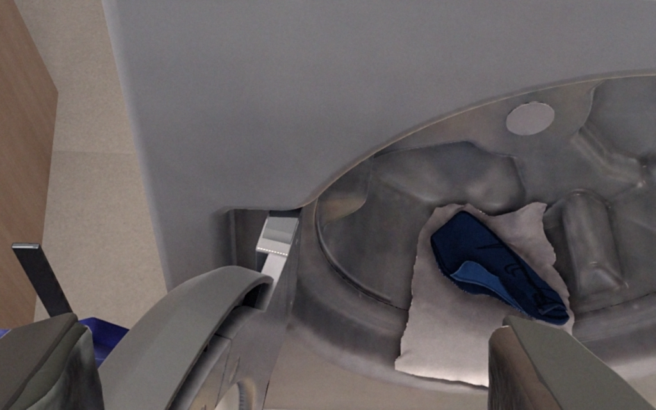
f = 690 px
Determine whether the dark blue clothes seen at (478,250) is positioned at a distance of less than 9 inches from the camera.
Nope.
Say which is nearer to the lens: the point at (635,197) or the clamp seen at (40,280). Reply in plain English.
The clamp seen at (40,280) is closer to the camera.
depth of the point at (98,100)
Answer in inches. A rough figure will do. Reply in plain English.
About 64 inches from the camera.
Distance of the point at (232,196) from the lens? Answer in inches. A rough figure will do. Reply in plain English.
Roughly 10 inches.
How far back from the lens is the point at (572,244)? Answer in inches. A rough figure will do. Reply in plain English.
Estimated at 17 inches.
